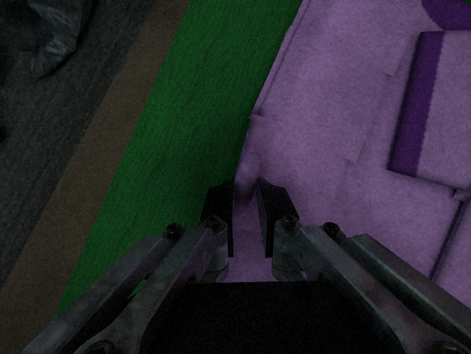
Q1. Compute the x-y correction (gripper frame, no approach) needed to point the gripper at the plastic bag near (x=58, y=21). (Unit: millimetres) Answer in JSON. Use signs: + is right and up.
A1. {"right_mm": -273, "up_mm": 149}

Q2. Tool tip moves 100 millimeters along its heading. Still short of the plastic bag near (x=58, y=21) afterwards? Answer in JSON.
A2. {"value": true}

